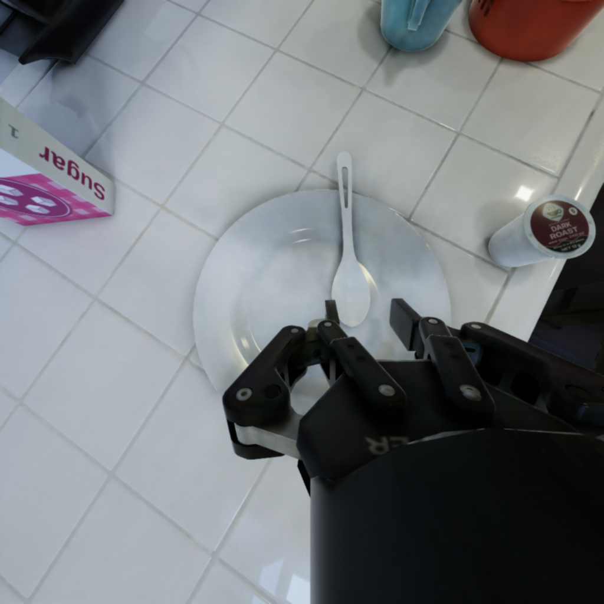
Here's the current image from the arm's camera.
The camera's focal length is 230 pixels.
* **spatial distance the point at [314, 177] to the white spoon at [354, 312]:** 5.7 inches
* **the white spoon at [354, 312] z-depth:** 7.7 inches
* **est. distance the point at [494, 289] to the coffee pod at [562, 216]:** 2.6 inches
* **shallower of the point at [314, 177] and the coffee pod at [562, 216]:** The coffee pod at [562, 216]
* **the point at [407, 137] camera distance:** 9.2 inches
